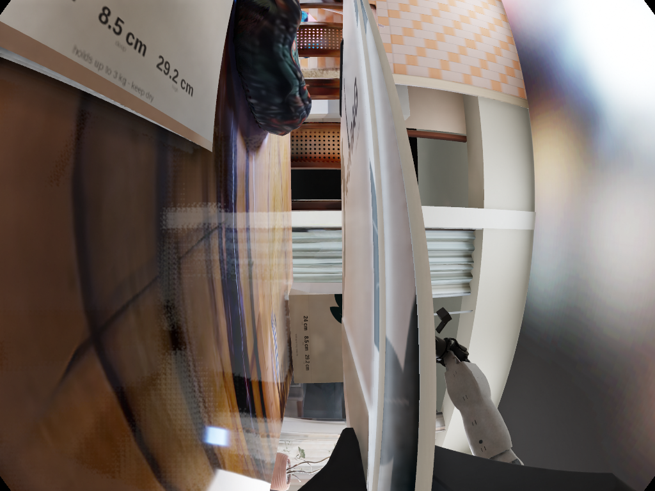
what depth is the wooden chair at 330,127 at 77.2 cm
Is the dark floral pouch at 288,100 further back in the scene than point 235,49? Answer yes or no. Yes
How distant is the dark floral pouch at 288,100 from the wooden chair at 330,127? 50.5 cm
